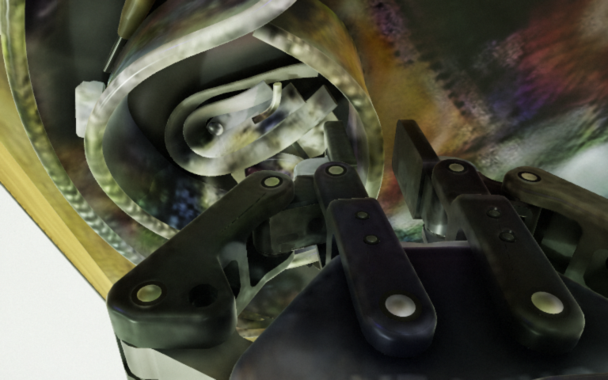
What is the true 3D distance from the spot at pixel <88, 90> to the spot at pixel <553, 75>?

17.5 cm

What's the camera depth reading for the spot at pixel <535, 135>?

19.6 cm

How far apart, point to point, are the spot at pixel <462, 257> and the spot at pixel <461, 163>?

4.1 cm

